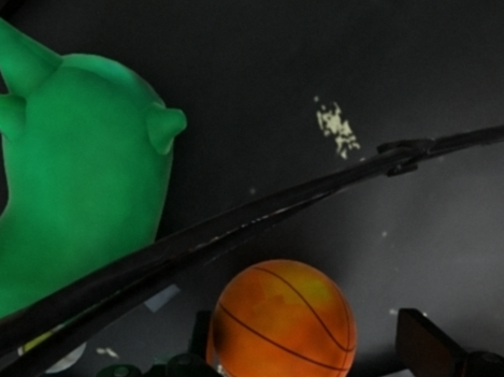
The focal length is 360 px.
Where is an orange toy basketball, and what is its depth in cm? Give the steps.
Position in the image: (294, 323)
Endpoints: (220, 295), (350, 367)
Apparent size = √((350 − 220)² + (367 − 295)²) = 149 px
Actual size ≈ 5.9 cm
Distance = focal length × actual size / apparent size = 360 × 5.9 / 149 = 14.3 cm
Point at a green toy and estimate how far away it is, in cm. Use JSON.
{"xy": [47, 237], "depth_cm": 12.6}
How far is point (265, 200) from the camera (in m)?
0.07
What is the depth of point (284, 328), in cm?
13.2
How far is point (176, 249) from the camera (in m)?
0.06
